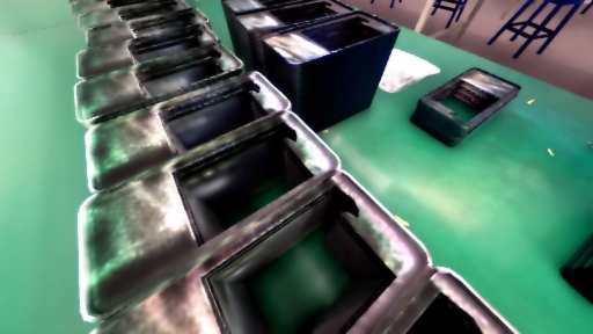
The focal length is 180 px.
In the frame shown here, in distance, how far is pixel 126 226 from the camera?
0.382ft

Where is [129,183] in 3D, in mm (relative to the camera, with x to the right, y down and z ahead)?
(-120, 12, 132)

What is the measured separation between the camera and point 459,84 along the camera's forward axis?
12.75 inches

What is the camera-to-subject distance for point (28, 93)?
359 millimetres

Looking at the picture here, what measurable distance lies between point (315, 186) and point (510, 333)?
4.57 inches

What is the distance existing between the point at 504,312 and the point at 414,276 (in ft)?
0.531

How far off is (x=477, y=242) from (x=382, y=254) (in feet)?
0.592

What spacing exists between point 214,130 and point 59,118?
324 mm

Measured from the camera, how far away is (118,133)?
161 millimetres

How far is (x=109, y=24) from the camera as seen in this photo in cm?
28.7

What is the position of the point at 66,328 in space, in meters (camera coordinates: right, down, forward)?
(-0.205, 0.144, 0.165)

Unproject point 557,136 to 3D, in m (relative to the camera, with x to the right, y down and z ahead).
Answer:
(0.411, -0.048, 0.290)

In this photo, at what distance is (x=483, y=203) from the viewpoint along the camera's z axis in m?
0.228

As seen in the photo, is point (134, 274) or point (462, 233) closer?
point (134, 274)

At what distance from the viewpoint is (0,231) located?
212 mm

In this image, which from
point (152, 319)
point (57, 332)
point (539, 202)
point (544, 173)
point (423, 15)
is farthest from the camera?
point (423, 15)

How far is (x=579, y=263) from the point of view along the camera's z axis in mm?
179

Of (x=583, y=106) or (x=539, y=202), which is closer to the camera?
(x=539, y=202)

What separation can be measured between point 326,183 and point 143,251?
4.73 inches

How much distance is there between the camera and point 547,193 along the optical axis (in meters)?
0.236

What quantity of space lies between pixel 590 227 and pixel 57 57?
3.246ft

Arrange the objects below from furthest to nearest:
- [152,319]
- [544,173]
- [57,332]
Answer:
1. [544,173]
2. [57,332]
3. [152,319]
